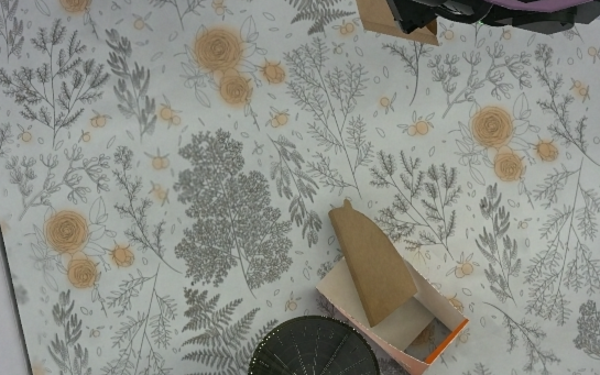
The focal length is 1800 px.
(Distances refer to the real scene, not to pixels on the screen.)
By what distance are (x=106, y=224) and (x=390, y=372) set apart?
0.29 meters

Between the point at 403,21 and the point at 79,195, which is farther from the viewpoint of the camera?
the point at 79,195

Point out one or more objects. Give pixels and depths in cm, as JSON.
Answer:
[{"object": "brown coffee filter", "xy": [356, 240], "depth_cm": 162.4}]

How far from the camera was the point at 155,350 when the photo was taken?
1.64m

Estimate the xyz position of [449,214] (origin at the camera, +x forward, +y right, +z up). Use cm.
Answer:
(166.8, 13.9, -2.5)

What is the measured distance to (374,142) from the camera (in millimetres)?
1678

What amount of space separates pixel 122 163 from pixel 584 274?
1.438 feet

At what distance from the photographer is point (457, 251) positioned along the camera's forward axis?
1662 mm

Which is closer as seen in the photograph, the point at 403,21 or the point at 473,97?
the point at 403,21

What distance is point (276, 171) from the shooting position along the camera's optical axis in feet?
5.48

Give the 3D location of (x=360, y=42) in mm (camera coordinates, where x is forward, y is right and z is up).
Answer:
(1696, 57, 137)

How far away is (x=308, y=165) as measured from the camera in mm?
1673

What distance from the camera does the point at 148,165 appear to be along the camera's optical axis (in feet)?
5.48

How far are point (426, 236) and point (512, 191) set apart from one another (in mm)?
91

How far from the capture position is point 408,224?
1.67 m

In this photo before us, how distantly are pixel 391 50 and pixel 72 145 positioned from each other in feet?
1.02

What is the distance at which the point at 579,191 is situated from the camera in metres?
1.67
